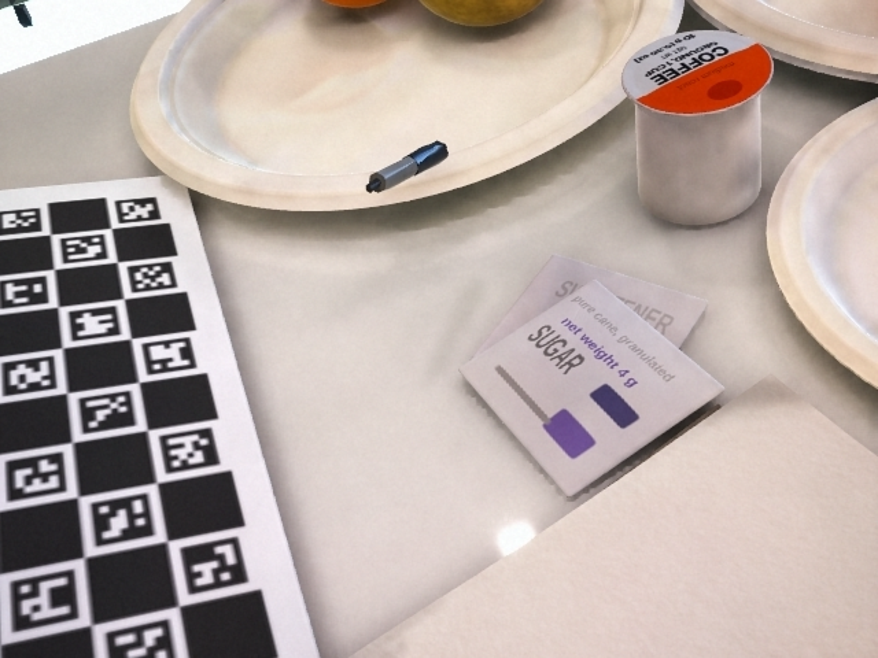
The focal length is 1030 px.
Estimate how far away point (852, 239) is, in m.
0.302
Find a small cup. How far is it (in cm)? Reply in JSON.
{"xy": [689, 185], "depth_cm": 31.0}
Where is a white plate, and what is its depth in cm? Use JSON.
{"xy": [855, 74], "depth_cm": 33.3}
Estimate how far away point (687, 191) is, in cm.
31.1
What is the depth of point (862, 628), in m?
0.220
